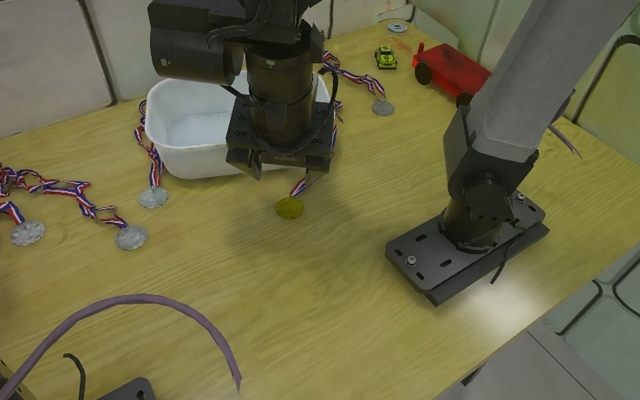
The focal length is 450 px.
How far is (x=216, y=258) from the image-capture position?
51.3 centimetres

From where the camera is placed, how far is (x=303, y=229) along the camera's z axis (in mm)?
545

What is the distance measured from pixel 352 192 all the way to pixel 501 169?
0.750 feet

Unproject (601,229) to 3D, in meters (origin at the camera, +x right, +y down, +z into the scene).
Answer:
(0.356, 0.037, 0.561)

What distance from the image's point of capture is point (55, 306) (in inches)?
18.34

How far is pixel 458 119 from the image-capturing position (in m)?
0.423

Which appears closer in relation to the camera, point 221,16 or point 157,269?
point 221,16

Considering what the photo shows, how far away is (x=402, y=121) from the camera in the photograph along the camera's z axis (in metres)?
0.695

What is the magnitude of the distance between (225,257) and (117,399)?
0.183m

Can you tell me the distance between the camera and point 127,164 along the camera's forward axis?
611mm

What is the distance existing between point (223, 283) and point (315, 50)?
0.887 feet

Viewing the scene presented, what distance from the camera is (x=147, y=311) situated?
0.466m

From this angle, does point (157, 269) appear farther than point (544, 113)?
Yes

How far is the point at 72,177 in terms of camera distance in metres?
0.591

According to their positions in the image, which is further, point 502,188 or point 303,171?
point 303,171

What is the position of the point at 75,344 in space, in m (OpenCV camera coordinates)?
(-0.239, 0.142, 0.439)

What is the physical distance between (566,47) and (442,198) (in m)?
0.293

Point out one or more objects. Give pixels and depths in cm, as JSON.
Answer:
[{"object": "small toy car", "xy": [388, 61], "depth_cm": 79.2}, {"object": "medal", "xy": [18, 175], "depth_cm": 57.7}]
